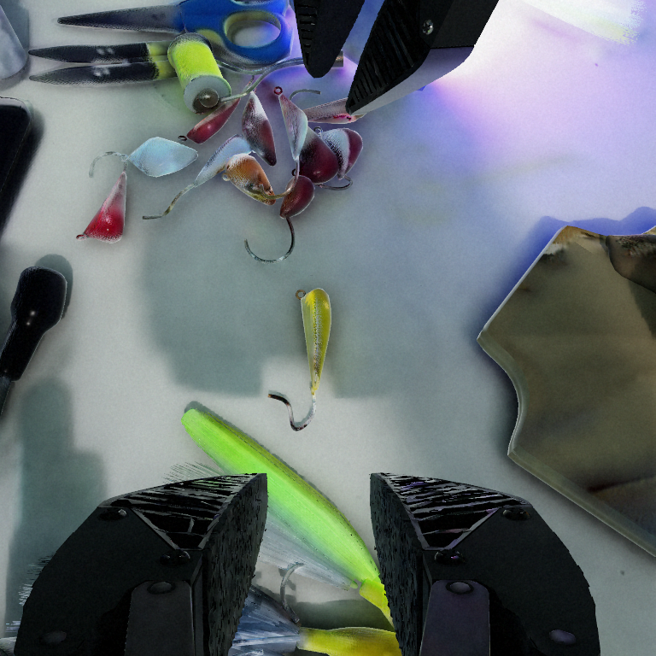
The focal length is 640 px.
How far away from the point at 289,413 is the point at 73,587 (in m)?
0.147

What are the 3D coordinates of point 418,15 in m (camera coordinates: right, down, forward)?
(0.031, -0.106, 0.217)

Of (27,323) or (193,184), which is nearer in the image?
(27,323)

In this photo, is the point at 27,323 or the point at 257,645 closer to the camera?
the point at 257,645

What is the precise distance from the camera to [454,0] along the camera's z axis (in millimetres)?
207

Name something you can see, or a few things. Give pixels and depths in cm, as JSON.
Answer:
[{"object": "black thread snips", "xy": [153, 68], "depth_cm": 33.1}, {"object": "lure", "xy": [298, 547], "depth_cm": 21.0}]

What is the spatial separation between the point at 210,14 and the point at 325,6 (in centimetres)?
12.9

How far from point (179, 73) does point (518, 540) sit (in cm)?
28.1

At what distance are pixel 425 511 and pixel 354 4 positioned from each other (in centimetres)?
21.6

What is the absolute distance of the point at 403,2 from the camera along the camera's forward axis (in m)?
0.220

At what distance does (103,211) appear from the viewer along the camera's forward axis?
0.276 metres

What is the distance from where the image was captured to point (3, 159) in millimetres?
300

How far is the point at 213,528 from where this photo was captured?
113 millimetres

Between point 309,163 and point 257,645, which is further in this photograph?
point 309,163

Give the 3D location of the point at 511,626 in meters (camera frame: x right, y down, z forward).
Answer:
(0.024, 0.040, 0.085)

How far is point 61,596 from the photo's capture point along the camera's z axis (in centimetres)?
8.9

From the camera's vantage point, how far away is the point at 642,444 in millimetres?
206

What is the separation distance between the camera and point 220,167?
292 millimetres
